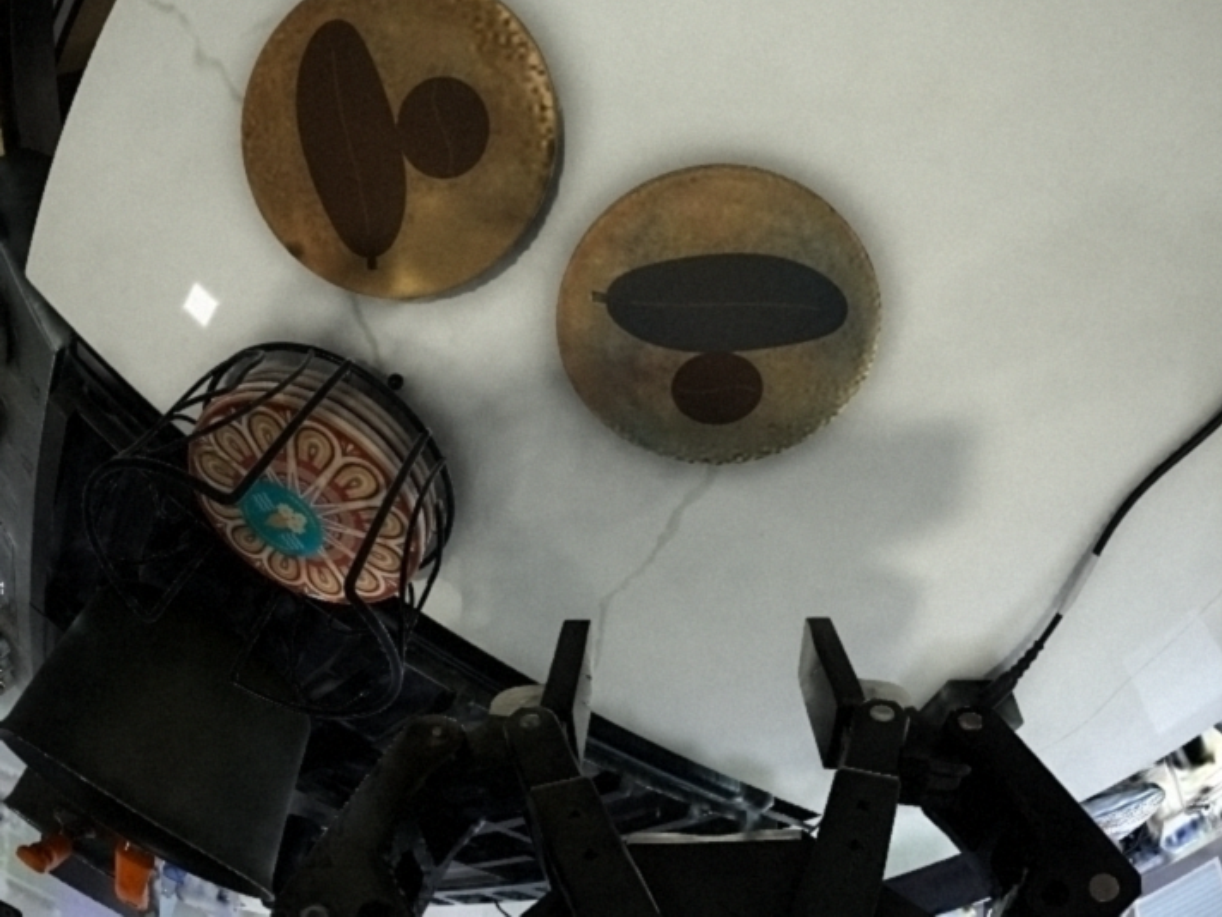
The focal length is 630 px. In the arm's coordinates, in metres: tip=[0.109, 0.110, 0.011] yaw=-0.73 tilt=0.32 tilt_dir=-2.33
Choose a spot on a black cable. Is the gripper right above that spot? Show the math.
Black cable: pixel (1083, 576)
Spot straight below the gripper: (690, 473)
Error right in the image ≈ 0.194 m
Error up in the image ≈ -0.060 m
Image right, in the arm's axes = (cos(yaw), sin(yaw)) = (cos(-0.73), sin(-0.73)) = (0.745, -0.667)
Image up, in the arm's axes = (-sin(yaw), cos(yaw)) = (0.667, 0.745)
Move = error right × image right + error up × image up = 0.194 × (0.745, -0.667) + (-0.060) × (0.667, 0.745) = (0.105, -0.174) m
Target = tip + move = (0.109, 0.110) + (0.105, -0.174) = (0.214, -0.064) m
Length of the move = √(0.105² + (-0.174)²) = 0.203 m
Lined up (within 0.02 m)? 0.203 ≥ 0.02, so no
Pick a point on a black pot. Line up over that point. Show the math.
Black pot: pixel (136, 684)
Spot straight below the gripper: (690, 473)
Error right in the image ≈ -0.238 m
Error up in the image ≈ -0.058 m
Image right, in the arm's axes = (cos(yaw), sin(yaw)) = (cos(-0.73), sin(-0.73)) = (0.745, -0.667)
Image up, in the arm's axes = (-sin(yaw), cos(yaw)) = (0.667, 0.745)
Move = error right × image right + error up × image up = -0.238 × (0.745, -0.667) + (-0.058) × (0.667, 0.745) = (-0.216, 0.116) m
Target = tip + move = (0.109, 0.110) + (-0.216, 0.116) = (-0.107, 0.226) m
Length of the move = √((-0.216)² + 0.116²) = 0.245 m
Lined up to begin with (within 0.02 m)? 0.245 ≥ 0.02, so no
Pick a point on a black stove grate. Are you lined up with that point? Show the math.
Black stove grate: pixel (54, 443)
Spot straight below the gripper: (690, 473)
Error right in the image ≈ -0.288 m
Error up in the image ≈ 0.027 m
Image right, in the arm's axes = (cos(yaw), sin(yaw)) = (cos(-0.73), sin(-0.73)) = (0.745, -0.667)
Image up, in the arm's axes = (-sin(yaw), cos(yaw)) = (0.667, 0.745)
Move = error right × image right + error up × image up = -0.288 × (0.745, -0.667) + 0.027 × (0.667, 0.745) = (-0.197, 0.212) m
Target = tip + move = (0.109, 0.110) + (-0.197, 0.212) = (-0.088, 0.322) m
Length of the move = √((-0.197)² + 0.212²) = 0.289 m
Lined up (within 0.02 m)? 0.289 ≥ 0.02, so no
